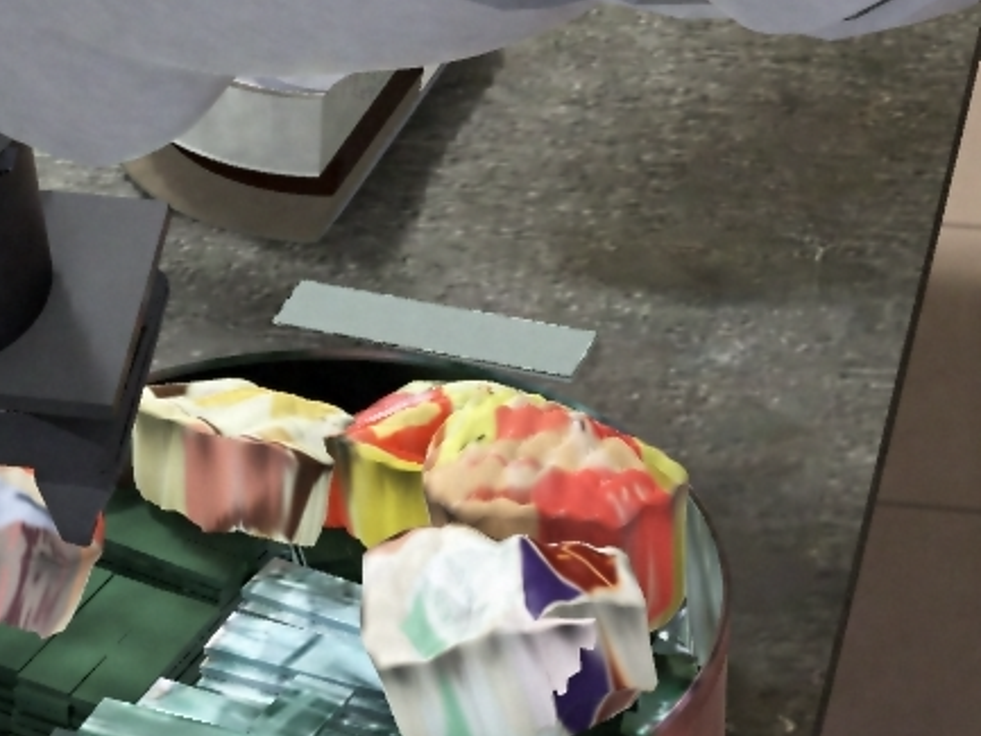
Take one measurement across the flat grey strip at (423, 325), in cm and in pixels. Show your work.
Real size ≈ 9.6 cm
Edge pixels: (287, 299), (584, 357)
Size in the image = sqrt((584 - 287)^2 + (357 - 299)^2) = 303 px
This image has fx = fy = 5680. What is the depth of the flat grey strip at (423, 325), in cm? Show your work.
Distance = focal length * real size / size in the image = 5680 * 9.6 / 303 = 180.0 cm
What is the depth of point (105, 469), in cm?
136.2
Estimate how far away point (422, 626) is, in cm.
147.1
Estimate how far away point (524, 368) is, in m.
1.705
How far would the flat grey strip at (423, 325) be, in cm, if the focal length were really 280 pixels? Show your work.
Distance = focal length * real size / size in the image = 280 * 9.6 / 303 = 8.9 cm
